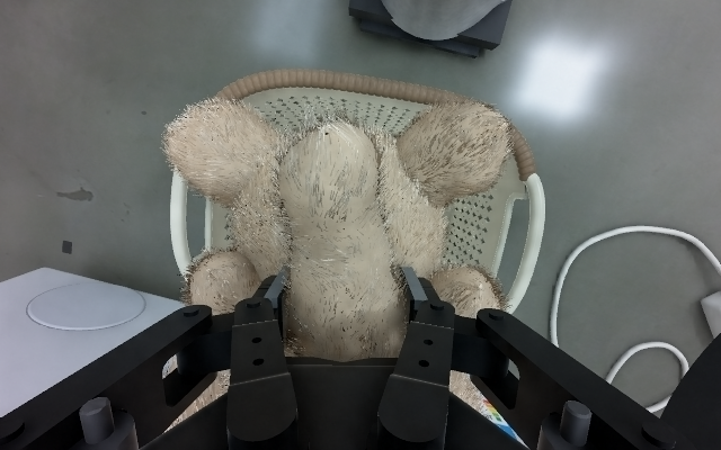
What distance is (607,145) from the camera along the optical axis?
42.2 cm

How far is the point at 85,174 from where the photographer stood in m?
0.421

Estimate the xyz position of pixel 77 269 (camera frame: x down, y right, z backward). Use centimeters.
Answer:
(6.0, -38.0, -44.6)

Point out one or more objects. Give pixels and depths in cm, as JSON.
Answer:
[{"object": "plush toy", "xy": [335, 190], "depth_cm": 9.0}]

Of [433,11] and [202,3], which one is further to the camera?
[202,3]

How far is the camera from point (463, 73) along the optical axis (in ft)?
1.320

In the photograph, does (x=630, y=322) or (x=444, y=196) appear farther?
(x=630, y=322)

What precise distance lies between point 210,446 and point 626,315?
582 millimetres

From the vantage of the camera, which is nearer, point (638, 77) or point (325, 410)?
point (325, 410)

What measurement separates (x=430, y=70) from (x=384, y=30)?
0.070m

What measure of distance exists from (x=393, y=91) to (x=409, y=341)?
0.220 metres

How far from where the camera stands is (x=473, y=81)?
0.404m

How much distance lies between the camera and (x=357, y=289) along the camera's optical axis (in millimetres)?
111

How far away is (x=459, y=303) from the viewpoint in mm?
162

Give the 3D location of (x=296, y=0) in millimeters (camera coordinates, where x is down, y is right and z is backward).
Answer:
(-259, -73, -384)

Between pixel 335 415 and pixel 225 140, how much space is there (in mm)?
158

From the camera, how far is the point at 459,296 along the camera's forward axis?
0.164 meters

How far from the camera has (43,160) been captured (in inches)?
16.40
